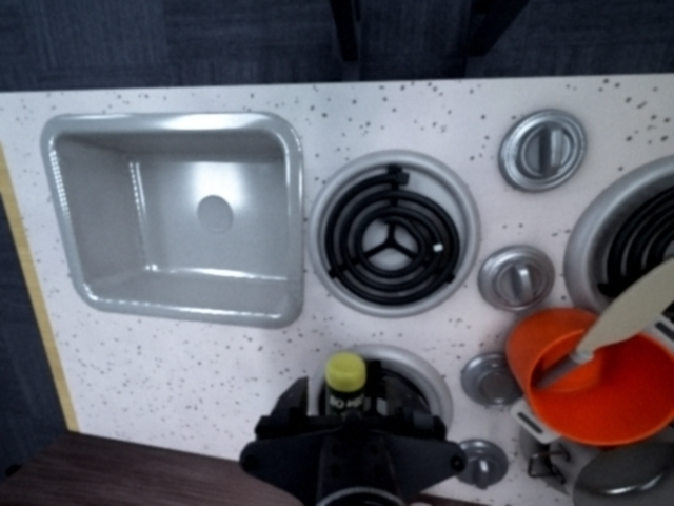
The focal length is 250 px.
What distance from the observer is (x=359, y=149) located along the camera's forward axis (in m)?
0.197

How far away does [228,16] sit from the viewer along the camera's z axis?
28.46 inches

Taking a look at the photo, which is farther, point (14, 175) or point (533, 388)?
point (14, 175)

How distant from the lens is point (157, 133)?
215mm

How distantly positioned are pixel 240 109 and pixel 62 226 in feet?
0.710

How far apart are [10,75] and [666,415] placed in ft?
5.398

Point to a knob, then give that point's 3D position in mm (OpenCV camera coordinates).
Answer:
(546, 136), at (138, -77, 168)

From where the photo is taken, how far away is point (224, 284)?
0.298 metres

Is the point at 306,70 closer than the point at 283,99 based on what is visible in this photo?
No

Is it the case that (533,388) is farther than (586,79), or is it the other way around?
(533,388)

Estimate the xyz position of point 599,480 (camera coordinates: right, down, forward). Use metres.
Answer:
(0.221, 0.191, 0.213)

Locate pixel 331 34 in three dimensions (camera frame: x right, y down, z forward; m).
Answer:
(-0.016, -0.602, 0.698)

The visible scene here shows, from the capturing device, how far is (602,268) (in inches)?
7.44

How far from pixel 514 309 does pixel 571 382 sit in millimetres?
75

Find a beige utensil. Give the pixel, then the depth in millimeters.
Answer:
(653, 302), 131 millimeters

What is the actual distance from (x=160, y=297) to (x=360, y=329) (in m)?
0.211

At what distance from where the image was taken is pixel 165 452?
0.989 feet

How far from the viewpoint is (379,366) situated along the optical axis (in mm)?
224

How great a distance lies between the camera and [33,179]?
0.802 ft
